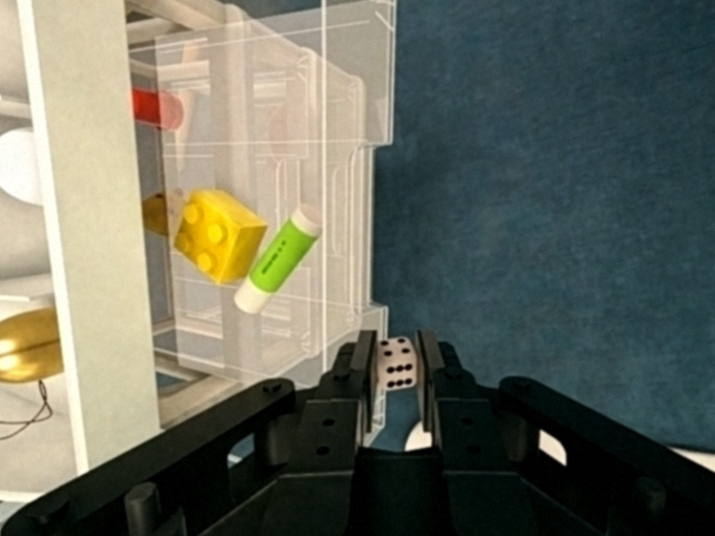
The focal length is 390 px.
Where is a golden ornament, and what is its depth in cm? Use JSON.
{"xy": [6, 361], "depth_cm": 14.9}
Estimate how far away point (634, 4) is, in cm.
23.7
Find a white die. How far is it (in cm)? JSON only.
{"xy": [404, 355], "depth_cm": 15.2}
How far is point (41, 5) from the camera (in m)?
0.12
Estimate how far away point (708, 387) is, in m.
0.25
